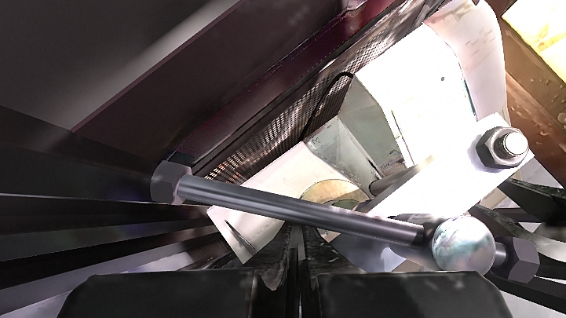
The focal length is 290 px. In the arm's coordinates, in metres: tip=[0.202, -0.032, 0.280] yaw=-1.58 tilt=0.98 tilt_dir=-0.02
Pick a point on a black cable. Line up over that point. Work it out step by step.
Black cable: at (319, 105)
Spot straight below the gripper: (296, 213)
Error right in the image ≈ 0.043 m
Error up in the image ≈ 0.189 m
Image right, in the arm's axes = (cos(yaw), sin(yaw)) = (cos(-1.58), sin(-1.58)) = (-0.009, -1.000)
Image up, in the arm's axes = (-sin(yaw), cos(yaw)) = (1.000, -0.009)
Move = error right × image right + error up × image up = 0.043 × (-0.009, -1.000) + 0.189 × (1.000, -0.009) = (0.189, -0.045) m
Target = tip + move = (0.202, -0.032) + (0.189, -0.045) = (0.391, -0.077) m
Length of the move = √(0.189² + (-0.045)²) = 0.194 m
Lined up before the move (within 0.02 m)? 0.194 ≥ 0.02, so no
